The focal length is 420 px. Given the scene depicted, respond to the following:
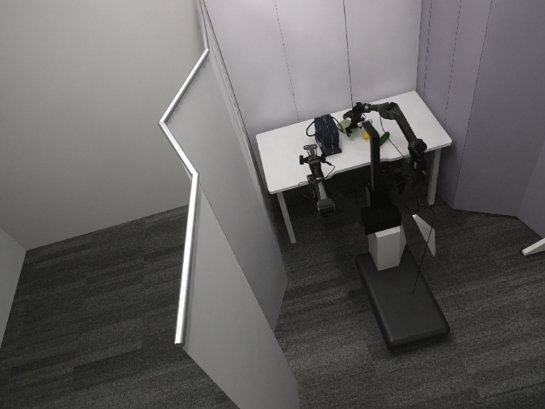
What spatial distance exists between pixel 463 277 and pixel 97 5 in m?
2.845

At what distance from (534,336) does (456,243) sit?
29.16 inches

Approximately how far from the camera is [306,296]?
2.920 meters

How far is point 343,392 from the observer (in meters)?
2.468

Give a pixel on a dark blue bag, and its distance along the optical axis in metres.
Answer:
[323, 126], 2.695 metres

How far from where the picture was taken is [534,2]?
1888 millimetres

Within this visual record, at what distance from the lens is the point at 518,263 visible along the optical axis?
2.760 m

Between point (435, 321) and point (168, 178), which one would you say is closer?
point (435, 321)

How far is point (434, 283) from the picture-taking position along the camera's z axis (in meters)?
2.787

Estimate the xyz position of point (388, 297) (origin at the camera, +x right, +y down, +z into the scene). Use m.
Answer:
(0.732, 0.584, 2.623)

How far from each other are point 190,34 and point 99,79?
683mm

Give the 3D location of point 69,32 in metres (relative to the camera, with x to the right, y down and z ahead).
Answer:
(-1.222, -1.038, 2.507)

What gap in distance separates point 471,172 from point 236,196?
1681mm

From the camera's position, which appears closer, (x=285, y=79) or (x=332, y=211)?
(x=332, y=211)

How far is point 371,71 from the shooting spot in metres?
2.858

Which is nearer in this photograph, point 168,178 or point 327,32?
point 327,32

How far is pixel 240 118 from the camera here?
2.898 meters

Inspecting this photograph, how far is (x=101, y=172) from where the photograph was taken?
331.5 cm
